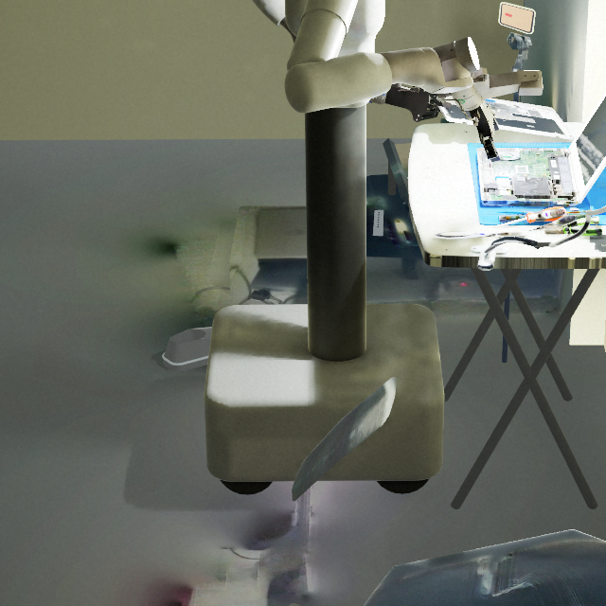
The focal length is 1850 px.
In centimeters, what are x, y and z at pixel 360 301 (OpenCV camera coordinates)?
(12.5, -0.3, 404.4)

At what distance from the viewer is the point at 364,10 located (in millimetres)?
3662

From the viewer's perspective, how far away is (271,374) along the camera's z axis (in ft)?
13.23

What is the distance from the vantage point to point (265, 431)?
155.89 inches

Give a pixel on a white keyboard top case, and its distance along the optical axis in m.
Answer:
[504,110], 4.204 m

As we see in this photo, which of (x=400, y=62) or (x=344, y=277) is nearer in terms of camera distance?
(x=400, y=62)

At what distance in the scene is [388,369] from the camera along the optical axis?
4.04 meters

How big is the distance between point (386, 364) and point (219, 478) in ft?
1.46

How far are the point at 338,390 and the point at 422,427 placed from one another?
0.20 m

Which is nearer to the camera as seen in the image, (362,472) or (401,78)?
(401,78)

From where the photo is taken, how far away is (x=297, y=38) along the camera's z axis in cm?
338.5

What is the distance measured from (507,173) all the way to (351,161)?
13.34 inches

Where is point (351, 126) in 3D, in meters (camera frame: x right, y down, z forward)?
(0.102, -0.368, 3.848)

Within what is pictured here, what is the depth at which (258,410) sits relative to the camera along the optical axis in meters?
3.94

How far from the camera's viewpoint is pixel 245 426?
12.976 feet

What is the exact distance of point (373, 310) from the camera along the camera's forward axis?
4.31 metres

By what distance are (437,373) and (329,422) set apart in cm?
27.2

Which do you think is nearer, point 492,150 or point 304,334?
point 492,150
